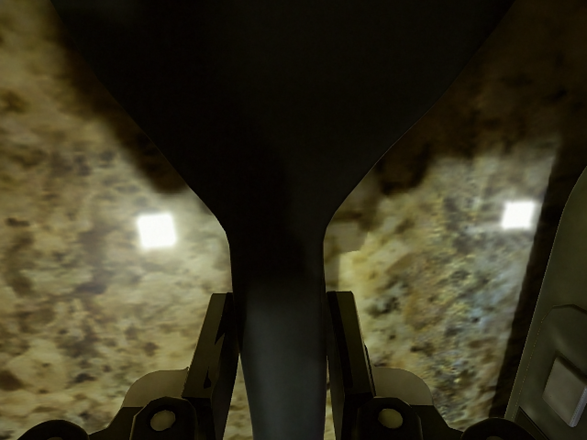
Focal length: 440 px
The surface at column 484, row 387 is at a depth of 19 cm.
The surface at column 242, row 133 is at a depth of 9 cm.
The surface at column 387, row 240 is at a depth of 14 cm.
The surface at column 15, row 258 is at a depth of 13 cm.
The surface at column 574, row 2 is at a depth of 11 cm.
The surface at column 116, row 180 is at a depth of 12 cm.
